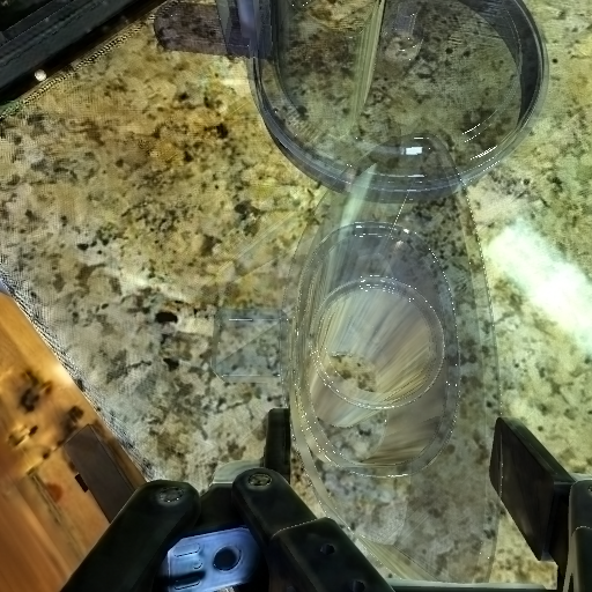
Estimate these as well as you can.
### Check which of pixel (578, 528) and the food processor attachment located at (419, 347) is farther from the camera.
The food processor attachment located at (419, 347), it's more distant.

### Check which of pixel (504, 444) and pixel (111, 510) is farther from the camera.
Pixel (111, 510), it's more distant.

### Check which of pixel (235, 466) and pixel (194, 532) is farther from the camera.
Pixel (235, 466), it's more distant.

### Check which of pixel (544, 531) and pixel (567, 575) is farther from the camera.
Pixel (544, 531), it's more distant.

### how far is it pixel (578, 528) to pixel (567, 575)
1.0 cm or so.

